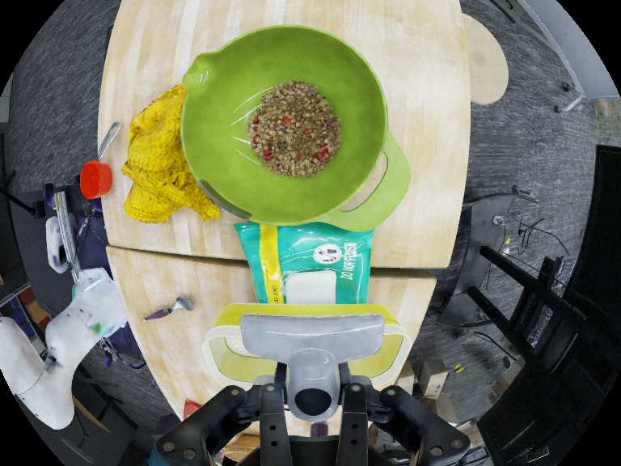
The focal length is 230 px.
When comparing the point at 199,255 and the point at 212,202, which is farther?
the point at 199,255

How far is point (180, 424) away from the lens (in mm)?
69

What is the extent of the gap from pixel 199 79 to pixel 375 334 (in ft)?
0.87

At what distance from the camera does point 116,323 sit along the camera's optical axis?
1.346ft

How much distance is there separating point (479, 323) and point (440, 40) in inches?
68.78

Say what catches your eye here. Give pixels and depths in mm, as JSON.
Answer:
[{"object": "lentils", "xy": [279, 110], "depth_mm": 240}, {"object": "green bowl", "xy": [318, 52], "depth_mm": 186}, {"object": "grey t-shaped utensil", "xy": [331, 336], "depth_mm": 125}, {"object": "red cup", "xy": [95, 182], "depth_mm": 281}, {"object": "purple handled spoon", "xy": [179, 302], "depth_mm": 349}]

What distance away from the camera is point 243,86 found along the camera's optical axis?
8.70 inches

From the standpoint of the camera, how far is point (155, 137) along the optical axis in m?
0.19

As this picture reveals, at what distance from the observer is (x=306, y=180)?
26.3cm

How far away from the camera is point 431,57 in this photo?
0.714 ft

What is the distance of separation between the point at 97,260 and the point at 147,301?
28.2cm

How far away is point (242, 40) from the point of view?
0.16m

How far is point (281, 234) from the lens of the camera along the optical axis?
0.26 metres

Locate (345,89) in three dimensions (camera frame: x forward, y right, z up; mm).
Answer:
(214, 37, 153)

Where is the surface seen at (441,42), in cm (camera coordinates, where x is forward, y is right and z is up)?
(20.7, 18.0, 26.1)

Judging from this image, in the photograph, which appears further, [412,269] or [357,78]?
[412,269]

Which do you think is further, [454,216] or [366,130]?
[454,216]

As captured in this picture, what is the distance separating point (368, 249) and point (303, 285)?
8.9 cm
